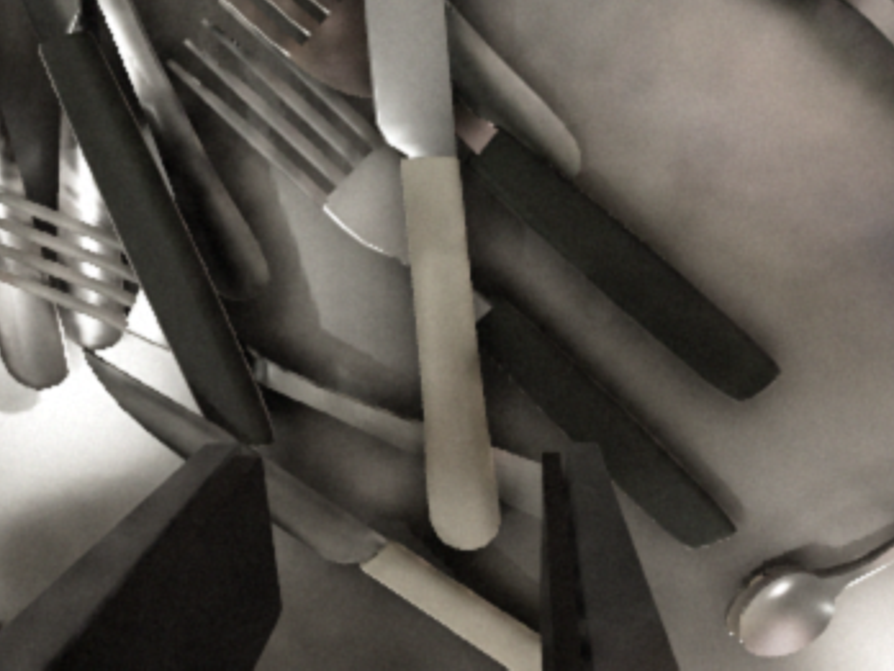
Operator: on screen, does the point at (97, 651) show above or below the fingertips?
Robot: below
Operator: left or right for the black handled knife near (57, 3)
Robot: left
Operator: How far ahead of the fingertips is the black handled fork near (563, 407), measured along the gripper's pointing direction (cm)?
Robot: approximately 8.3 centimetres
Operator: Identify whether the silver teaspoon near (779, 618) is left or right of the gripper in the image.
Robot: right
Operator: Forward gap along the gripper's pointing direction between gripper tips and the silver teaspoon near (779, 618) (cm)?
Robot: approximately 8.3 centimetres
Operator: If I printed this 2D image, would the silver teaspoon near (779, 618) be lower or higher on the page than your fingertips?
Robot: lower
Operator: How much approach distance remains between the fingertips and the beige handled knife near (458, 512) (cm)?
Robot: approximately 7.8 centimetres
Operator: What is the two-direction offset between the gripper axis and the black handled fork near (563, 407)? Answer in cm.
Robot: 2.5 centimetres right, 2.4 centimetres down
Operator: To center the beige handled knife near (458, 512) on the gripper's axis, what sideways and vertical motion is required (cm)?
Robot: 0.3 centimetres left, 5.2 centimetres down
